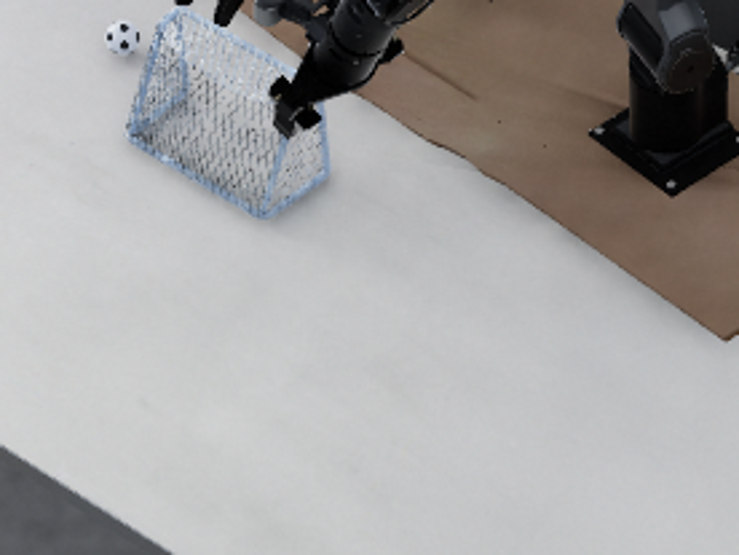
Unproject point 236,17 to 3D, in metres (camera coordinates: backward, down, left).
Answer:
(-4.464, -0.265, 0.135)

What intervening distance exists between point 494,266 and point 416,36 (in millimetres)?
333

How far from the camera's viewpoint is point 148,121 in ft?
14.120

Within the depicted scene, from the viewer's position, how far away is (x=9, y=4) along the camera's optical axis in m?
4.493

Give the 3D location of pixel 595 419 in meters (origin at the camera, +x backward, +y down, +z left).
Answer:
(-4.043, 0.131, -0.209)

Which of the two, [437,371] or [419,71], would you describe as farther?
[419,71]

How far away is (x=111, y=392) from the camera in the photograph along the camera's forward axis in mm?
4094

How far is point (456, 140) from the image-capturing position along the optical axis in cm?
430.6

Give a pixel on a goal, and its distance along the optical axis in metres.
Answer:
(145, 76), 4.298 metres

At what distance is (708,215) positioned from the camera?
4.215 metres

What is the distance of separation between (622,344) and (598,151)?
256 millimetres

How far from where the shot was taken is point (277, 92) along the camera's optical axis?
4089 millimetres

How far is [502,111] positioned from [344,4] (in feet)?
1.206

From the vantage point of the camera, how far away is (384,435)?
13.255 feet

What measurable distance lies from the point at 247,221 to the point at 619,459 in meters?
0.479

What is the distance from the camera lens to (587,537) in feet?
12.926
